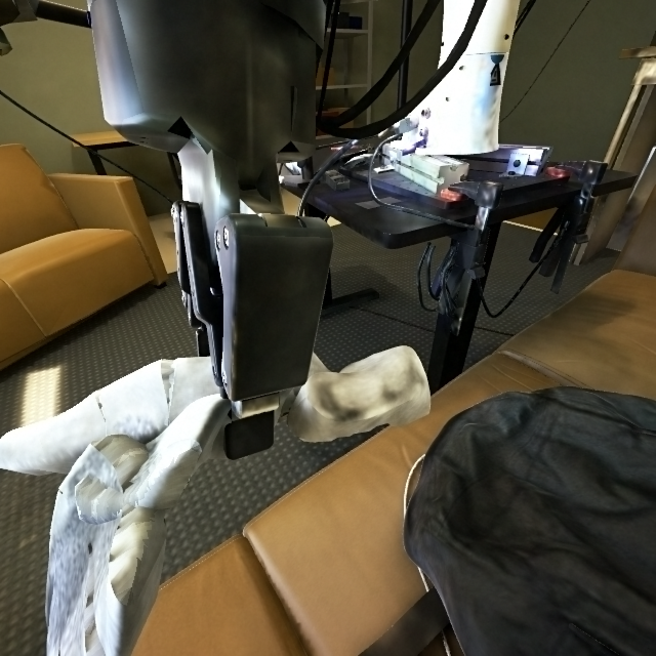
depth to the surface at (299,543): 40 cm
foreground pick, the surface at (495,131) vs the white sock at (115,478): The white sock at (115,478)
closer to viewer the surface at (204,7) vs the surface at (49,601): The surface at (204,7)
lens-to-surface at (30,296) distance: 135 cm
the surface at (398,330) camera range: 149 cm
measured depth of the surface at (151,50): 9 cm
